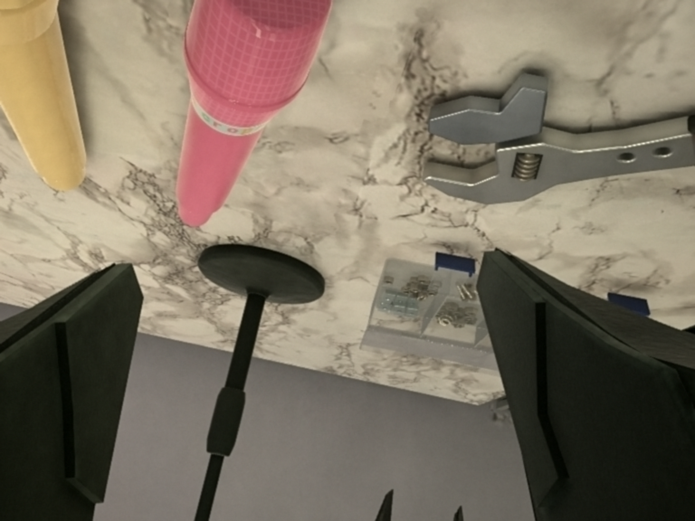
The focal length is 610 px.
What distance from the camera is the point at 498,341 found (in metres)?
0.128

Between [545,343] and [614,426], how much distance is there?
0.025 meters

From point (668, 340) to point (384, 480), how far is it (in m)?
0.856

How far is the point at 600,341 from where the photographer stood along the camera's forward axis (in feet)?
0.275

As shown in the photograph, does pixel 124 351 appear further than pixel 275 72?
No

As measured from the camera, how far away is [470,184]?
0.315 meters

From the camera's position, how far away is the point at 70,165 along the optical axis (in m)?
0.347

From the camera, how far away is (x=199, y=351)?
0.905m

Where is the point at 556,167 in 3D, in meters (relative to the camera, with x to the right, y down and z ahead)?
(0.098, -0.043, 0.287)

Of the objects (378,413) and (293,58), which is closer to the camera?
(293,58)

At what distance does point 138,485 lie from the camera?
839mm

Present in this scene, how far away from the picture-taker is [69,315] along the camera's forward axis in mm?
106

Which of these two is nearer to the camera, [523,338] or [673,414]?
[673,414]

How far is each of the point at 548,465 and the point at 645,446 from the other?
0.031 meters

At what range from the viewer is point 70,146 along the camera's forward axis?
0.327m

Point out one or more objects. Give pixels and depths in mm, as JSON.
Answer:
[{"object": "black microphone stand", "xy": [299, 279], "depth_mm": 496}, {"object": "pink microphone", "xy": [230, 45], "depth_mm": 197}]

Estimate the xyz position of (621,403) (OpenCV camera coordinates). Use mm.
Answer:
(35, 18, 78)

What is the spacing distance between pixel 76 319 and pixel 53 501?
3.0 centimetres
